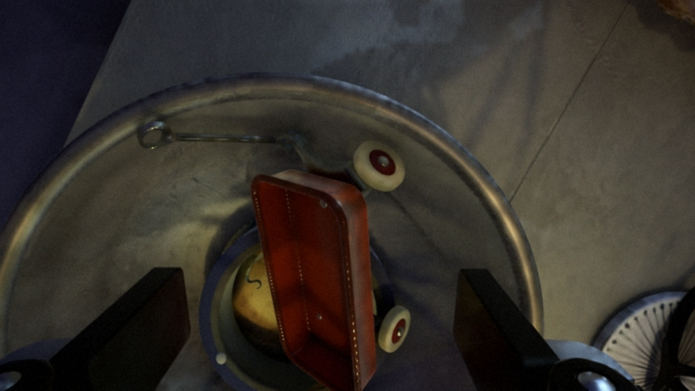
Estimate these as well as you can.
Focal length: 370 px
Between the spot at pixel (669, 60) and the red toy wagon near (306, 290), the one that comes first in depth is the red toy wagon near (306, 290).
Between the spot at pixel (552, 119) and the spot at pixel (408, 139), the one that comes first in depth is the spot at pixel (408, 139).
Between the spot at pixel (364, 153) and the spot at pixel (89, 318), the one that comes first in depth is the spot at pixel (364, 153).
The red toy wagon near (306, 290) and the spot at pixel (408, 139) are 9.2 centimeters apart.
